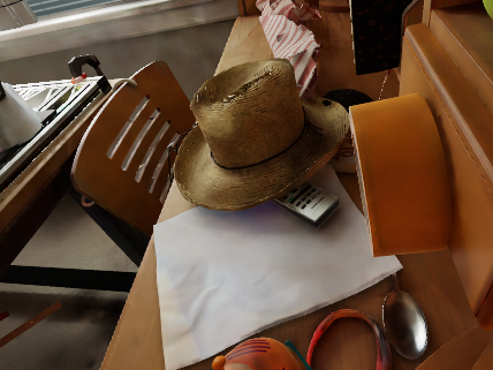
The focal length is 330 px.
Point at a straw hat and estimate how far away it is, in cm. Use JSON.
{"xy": [222, 149], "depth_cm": 48.4}
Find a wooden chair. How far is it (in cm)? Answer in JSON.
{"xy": [89, 181], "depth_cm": 59.2}
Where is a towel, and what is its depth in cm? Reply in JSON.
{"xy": [296, 46], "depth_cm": 65.0}
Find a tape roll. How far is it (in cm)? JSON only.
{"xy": [391, 182], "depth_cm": 19.8}
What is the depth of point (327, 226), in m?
0.430
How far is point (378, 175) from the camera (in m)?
0.199
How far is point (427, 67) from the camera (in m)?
0.224
